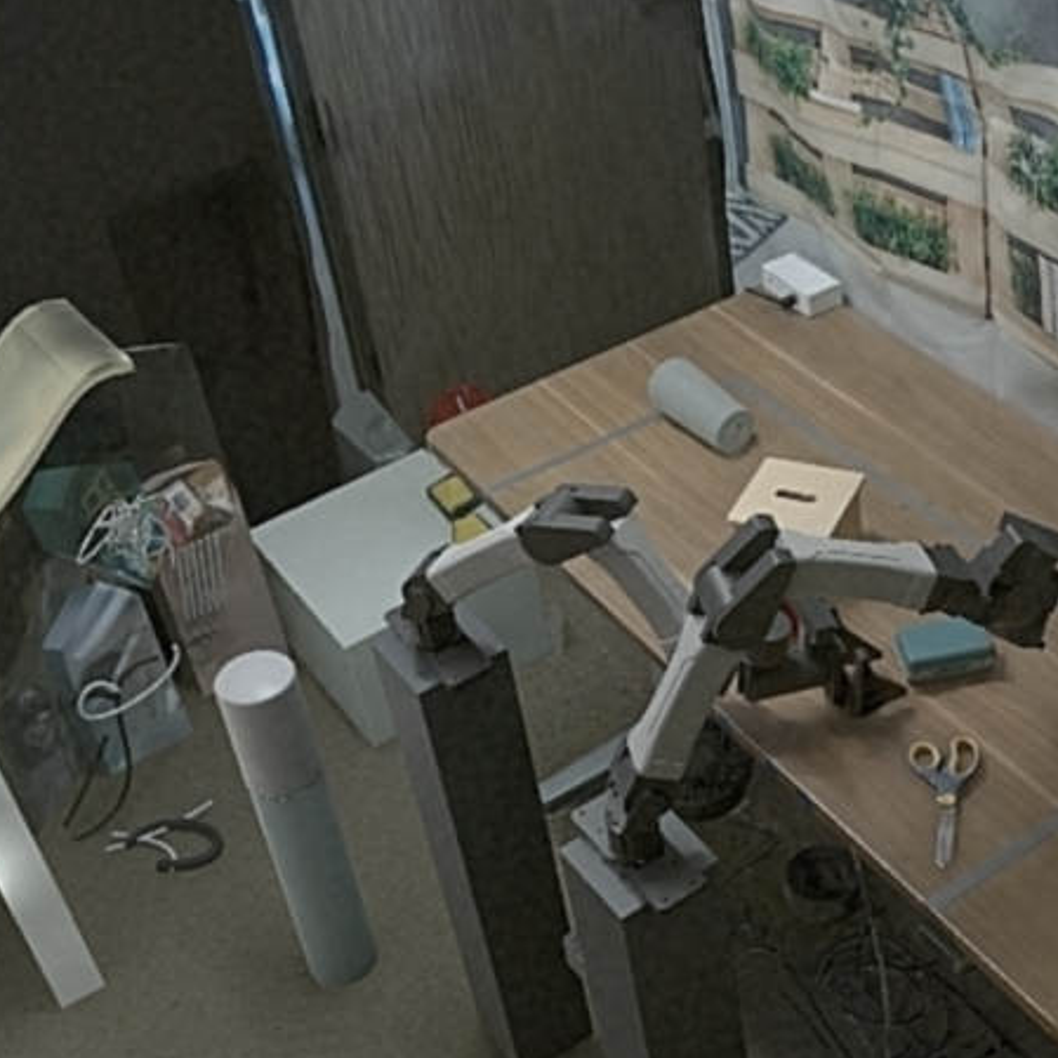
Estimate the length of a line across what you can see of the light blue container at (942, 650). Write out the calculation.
True span ≈ 12.0 cm
Endpoints: (899, 659), (991, 641)
Span in pixels = √((991 − 899)² + (659 − 641)²) = 94 px
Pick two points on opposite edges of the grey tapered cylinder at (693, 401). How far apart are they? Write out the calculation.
True span ≈ 18.7 cm
Endpoints: (655, 370), (744, 443)
Span in pixels = √((744 − 655)² + (443 − 370)²) = 115 px
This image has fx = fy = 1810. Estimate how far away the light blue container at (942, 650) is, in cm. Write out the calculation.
Distance = focal length × true span / span in pixels = 1810 × 12.0 / 94 = 231.1 cm
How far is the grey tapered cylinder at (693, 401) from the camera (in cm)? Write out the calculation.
Distance = focal length × true span / span in pixels = 1810 × 18.7 / 115 = 294.3 cm
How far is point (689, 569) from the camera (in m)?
2.563
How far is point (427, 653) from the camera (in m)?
2.454
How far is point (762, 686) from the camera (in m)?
2.222
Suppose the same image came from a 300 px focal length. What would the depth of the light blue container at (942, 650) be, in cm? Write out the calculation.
Distance = focal length × true span / span in pixels = 300 × 12.0 / 94 = 38.3 cm
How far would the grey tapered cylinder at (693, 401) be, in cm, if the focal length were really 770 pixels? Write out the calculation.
Distance = focal length × true span / span in pixels = 770 × 18.7 / 115 = 125.2 cm
